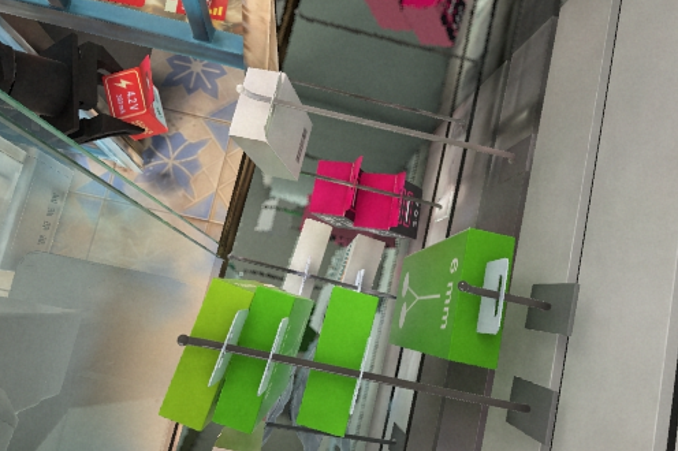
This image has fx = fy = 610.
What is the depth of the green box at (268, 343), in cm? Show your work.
Actual size ~ 8.1 cm
Edges: (240, 430), (286, 292)
Apparent size = sqrt((286 - 240)**2 + (430 - 292)**2) = 145 px
Distance from the camera = focal length * actual size / apparent size = 610 * 8.1 / 145 = 34.1 cm
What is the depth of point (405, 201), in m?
0.719
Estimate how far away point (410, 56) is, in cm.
63.4
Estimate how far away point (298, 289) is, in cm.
66.5
